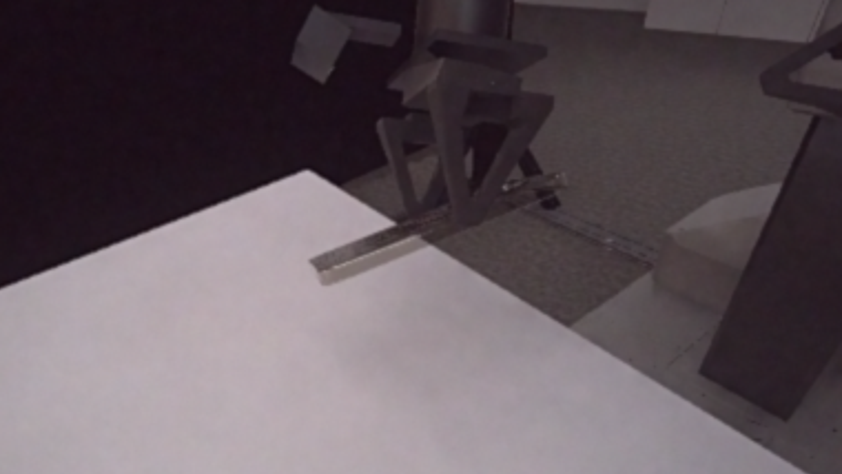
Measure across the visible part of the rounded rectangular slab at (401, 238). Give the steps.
Real size ≈ 8.7 cm
Opposite edges: (315, 274), (453, 218)
Apparent size = √((453 - 315)² + (274 - 218)²) = 149 px
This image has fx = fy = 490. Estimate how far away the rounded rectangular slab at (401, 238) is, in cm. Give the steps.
Depth = focal length · real size / apparent size = 490 · 8.7 / 149 = 28.6 cm
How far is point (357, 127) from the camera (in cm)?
183.9
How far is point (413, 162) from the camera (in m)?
2.074
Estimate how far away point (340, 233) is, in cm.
61.1
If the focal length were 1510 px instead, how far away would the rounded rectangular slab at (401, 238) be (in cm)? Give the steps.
Depth = focal length · real size / apparent size = 1510 · 8.7 / 149 = 88.2 cm
